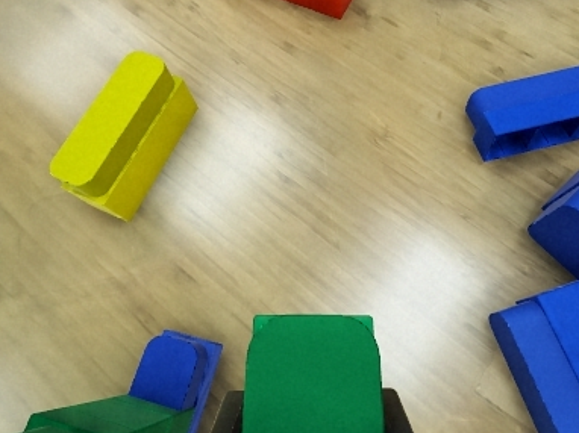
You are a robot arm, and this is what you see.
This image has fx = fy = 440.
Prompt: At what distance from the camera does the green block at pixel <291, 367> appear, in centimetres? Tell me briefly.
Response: The range from the camera to the green block at pixel <291, 367> is 9.1 centimetres.

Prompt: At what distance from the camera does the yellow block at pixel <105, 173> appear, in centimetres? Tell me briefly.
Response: The range from the camera to the yellow block at pixel <105, 173> is 25.4 centimetres.

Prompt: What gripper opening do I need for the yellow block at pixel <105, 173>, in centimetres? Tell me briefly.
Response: Width-wise, the yellow block at pixel <105, 173> comes in at 6.3 centimetres.

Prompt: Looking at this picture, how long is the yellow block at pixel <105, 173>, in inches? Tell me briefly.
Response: The longest visible dimension of the yellow block at pixel <105, 173> is 3.7 inches.

